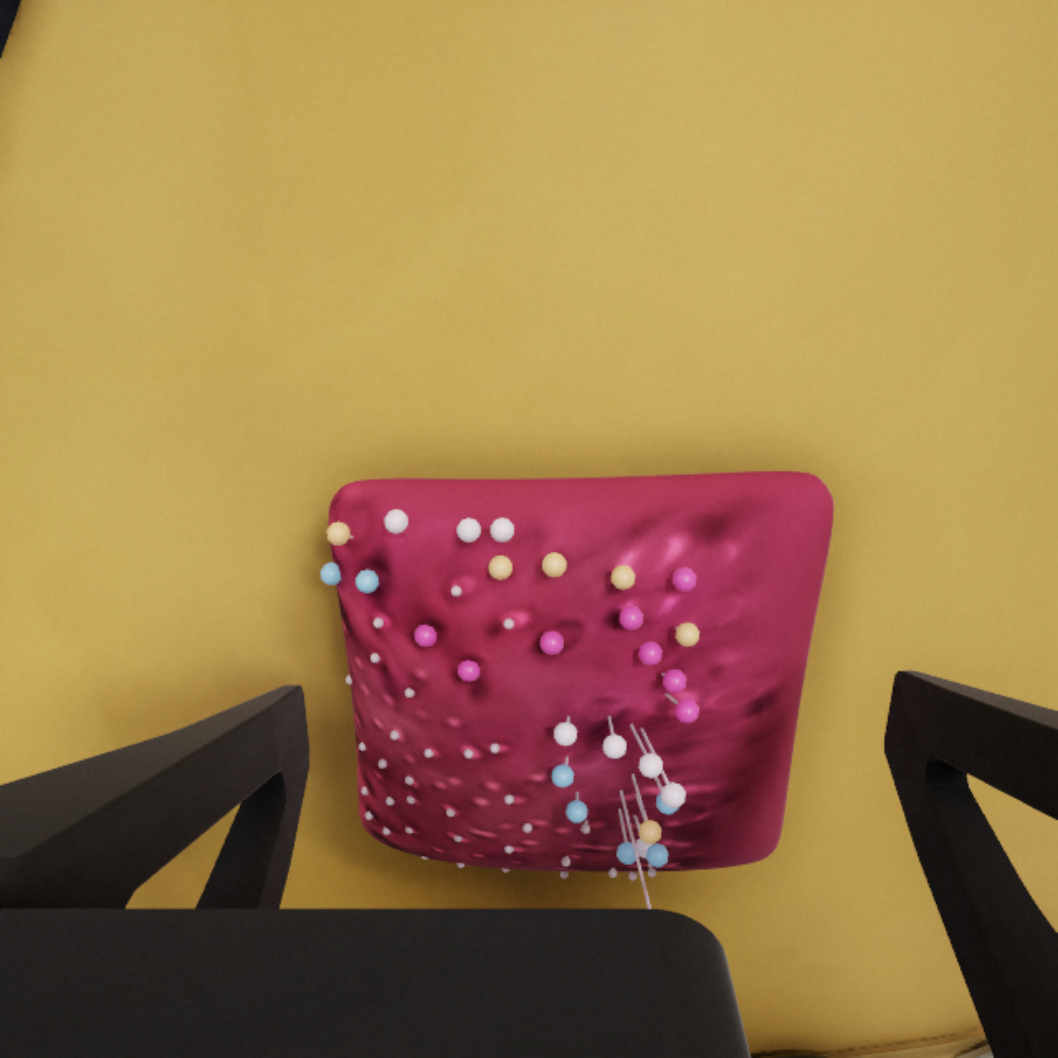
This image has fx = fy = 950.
What's the camera depth reading for the crimson pincushion? Tell me briefly. Seen from the camera, the crimson pincushion lies at a depth of 15.4 cm.
Let's figure out how wide the crimson pincushion is. Tell me briefly. The width of the crimson pincushion is 7.8 cm.
